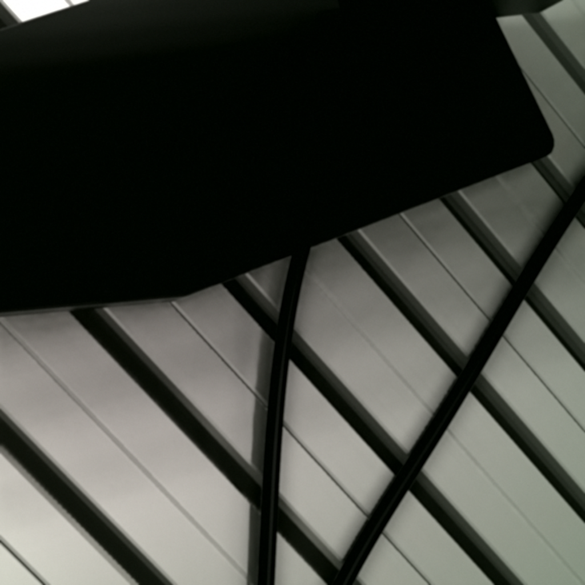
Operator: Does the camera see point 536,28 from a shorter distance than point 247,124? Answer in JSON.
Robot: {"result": false}
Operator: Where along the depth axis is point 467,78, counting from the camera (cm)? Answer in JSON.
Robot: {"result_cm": 55.3}
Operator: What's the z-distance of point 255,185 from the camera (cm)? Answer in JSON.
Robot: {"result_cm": 48.9}
